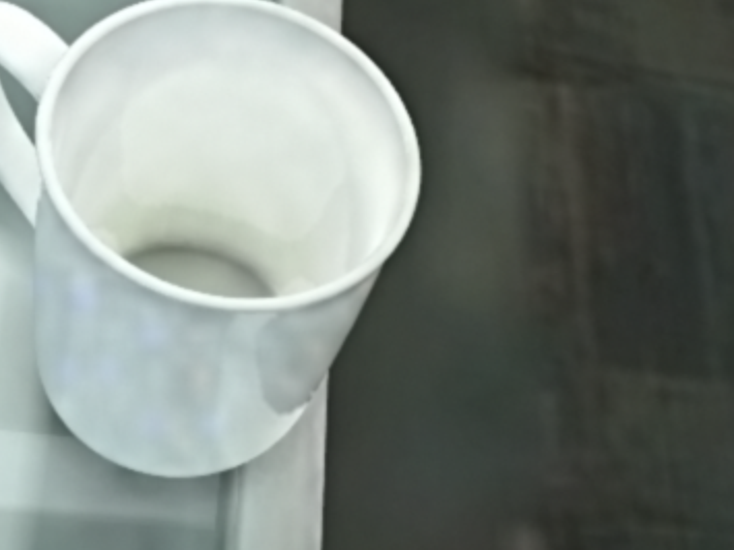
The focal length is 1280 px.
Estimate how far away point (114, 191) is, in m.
0.367
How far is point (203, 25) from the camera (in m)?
0.323
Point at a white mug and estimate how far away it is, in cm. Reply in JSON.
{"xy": [172, 226], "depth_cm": 39.7}
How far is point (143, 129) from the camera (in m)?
0.350
